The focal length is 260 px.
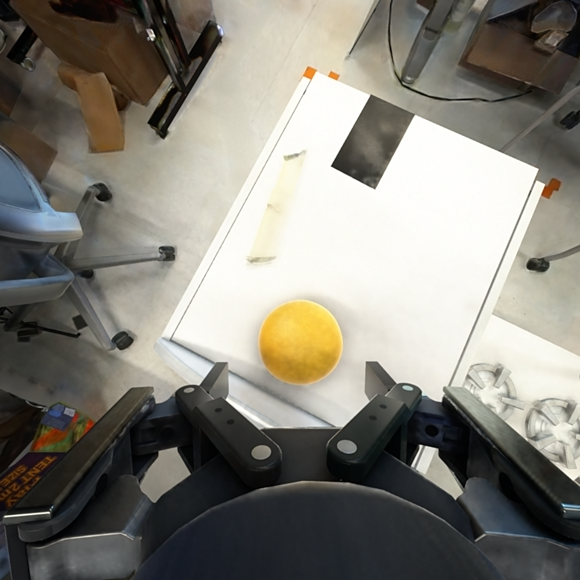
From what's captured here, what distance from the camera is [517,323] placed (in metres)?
1.042

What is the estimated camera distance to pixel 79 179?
3.693 ft

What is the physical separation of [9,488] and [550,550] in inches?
44.55

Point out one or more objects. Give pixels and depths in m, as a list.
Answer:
- orange ball shaped fruit (300, 344): 0.168 m

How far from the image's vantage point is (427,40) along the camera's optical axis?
1157 mm

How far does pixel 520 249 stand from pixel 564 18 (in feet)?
2.642

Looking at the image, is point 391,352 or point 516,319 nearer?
point 391,352

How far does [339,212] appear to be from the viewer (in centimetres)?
24.3

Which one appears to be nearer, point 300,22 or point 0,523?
point 0,523

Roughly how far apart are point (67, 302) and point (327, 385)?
1.273m

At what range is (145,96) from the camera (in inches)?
44.91

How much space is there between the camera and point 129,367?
1035 millimetres

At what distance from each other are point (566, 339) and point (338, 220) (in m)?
1.352

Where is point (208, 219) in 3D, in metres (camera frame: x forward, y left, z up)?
(1.101, 0.350, 0.303)

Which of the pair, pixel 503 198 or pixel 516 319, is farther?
pixel 516 319

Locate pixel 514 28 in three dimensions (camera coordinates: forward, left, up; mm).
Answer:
(1014, -886, 1031)

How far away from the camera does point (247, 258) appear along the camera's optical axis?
238 millimetres

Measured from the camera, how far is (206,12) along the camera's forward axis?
109.2cm
